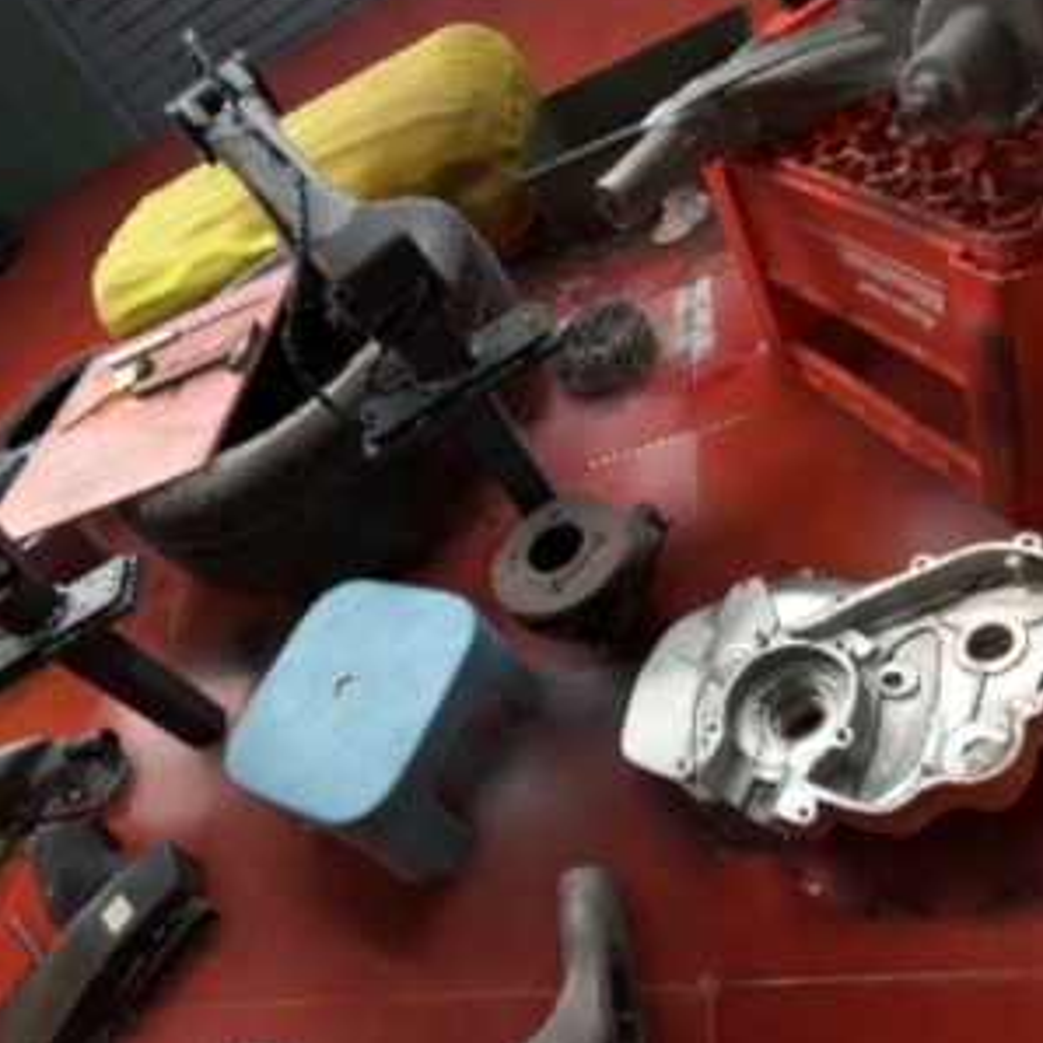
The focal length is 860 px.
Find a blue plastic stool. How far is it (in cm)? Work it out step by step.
Pixel: (288, 757)
Endpoints: (332, 832), (451, 595)
Span in pixels = √((451 − 332)² + (832 − 595)²) = 265 px
Real span ≈ 23.6 cm
Distance from the camera = focal length × real span ÷ span in pixels = 860 × 23.6 ÷ 265 = 76.6 cm
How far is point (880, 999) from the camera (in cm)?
56.6
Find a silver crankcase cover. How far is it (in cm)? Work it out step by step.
Pixel: (887, 670)
Endpoints: (864, 584), (906, 833)
Span in pixels = √((906 − 864)² + (833 − 584)²) = 253 px
Real span ≈ 19.1 cm
Distance from the camera = focal length × real span ÷ span in pixels = 860 × 19.1 ÷ 253 = 64.9 cm
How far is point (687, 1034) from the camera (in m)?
0.608
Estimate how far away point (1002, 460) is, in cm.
66.3
